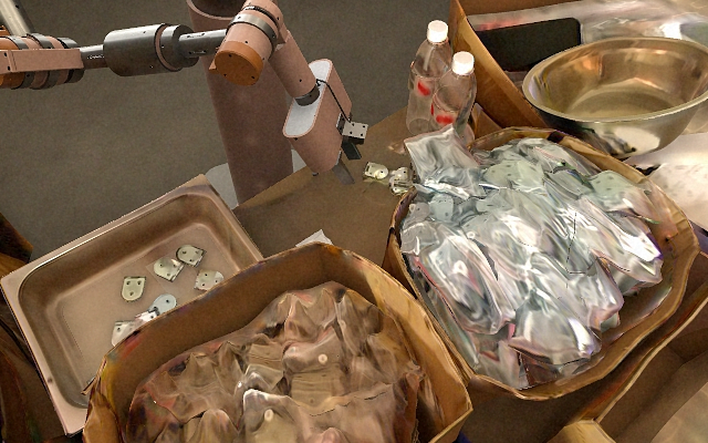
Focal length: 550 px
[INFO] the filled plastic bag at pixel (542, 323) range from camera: 0.582 m
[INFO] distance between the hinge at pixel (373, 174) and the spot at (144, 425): 0.559 m
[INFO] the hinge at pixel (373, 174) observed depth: 0.977 m
